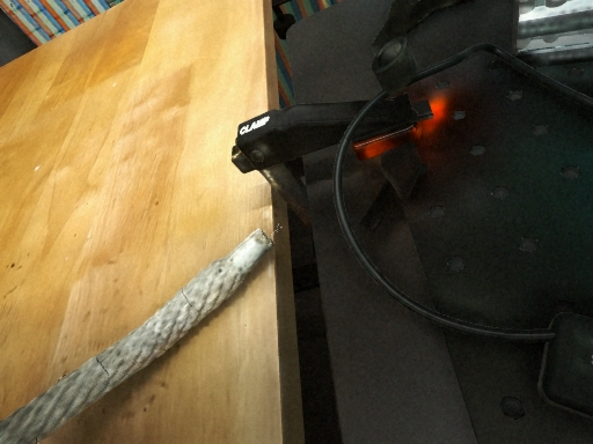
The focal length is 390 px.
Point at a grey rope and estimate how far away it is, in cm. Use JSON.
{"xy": [221, 283], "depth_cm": 19.1}
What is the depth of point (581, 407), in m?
0.098
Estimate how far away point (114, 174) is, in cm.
31.6
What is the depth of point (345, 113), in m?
0.178
